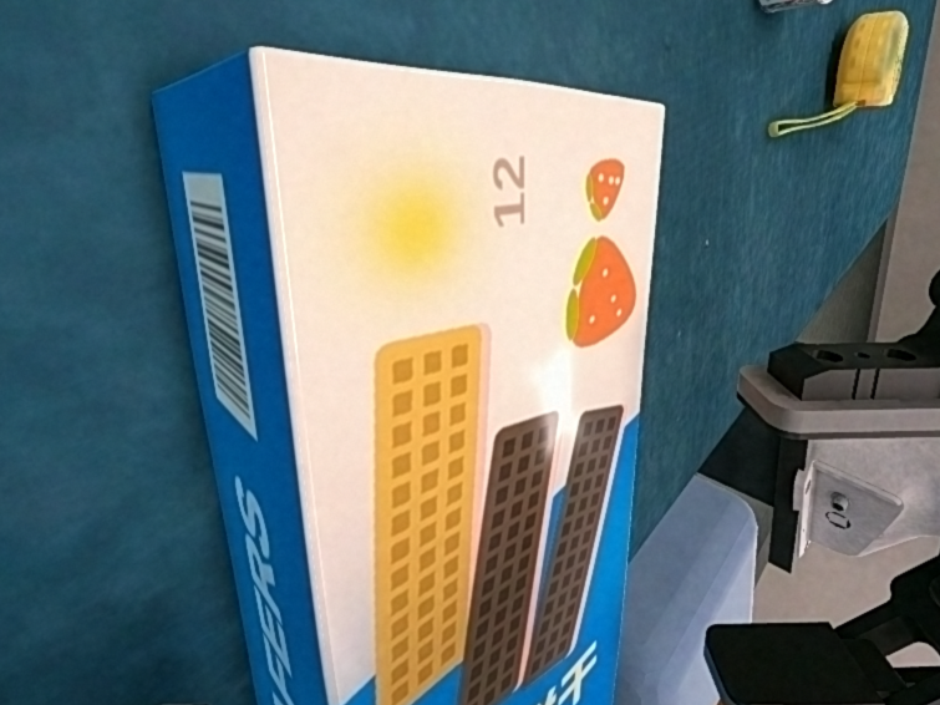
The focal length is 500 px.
Q: How far should I advance the hand so its fingertips are level with the cookie box at [441, 417]?
A: 13 millimetres
Q: how far is the hand from the spot at pixel [720, 176] at the finger tips
1) 263 millimetres
2) 538 millimetres
A: 1) 263 millimetres
Q: How far do I need to slide sideways to line up with the cookie box at [441, 417]?
A: left: 6 millimetres
Q: What would it take, sideways and vertically, for the arm to point at the spot at pixel [428, 490]?
1) left: 8 millimetres; down: 36 millimetres
2) left: 8 millimetres; up: 36 millimetres
A: 2) left: 8 millimetres; up: 36 millimetres
